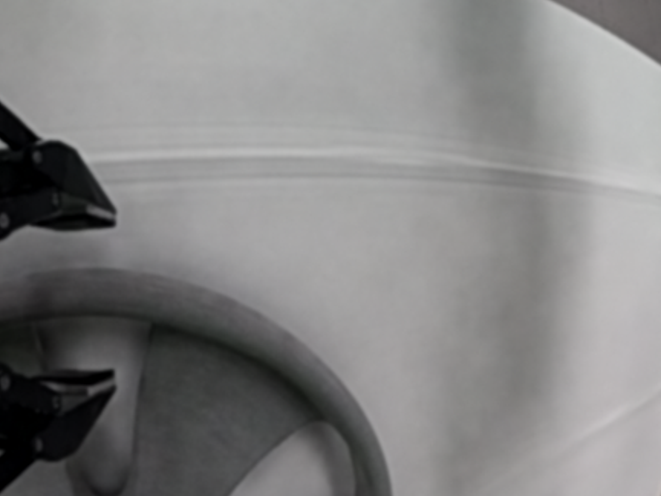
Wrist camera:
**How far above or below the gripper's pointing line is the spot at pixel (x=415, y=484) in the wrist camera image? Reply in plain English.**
In the gripper frame, the vertical correction needed to align with the spot at pixel (x=415, y=484) is 122 millimeters down.

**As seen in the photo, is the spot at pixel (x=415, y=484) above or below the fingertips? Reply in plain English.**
The spot at pixel (x=415, y=484) appears below the fingertips in the photo.

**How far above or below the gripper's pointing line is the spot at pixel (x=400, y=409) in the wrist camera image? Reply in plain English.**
In the gripper frame, the vertical correction needed to align with the spot at pixel (x=400, y=409) is 65 millimeters down.

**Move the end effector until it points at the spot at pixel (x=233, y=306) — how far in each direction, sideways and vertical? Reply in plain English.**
The sideways and vertical offset from the gripper's axis to the spot at pixel (x=233, y=306) is 54 millimeters right and 2 millimeters down.

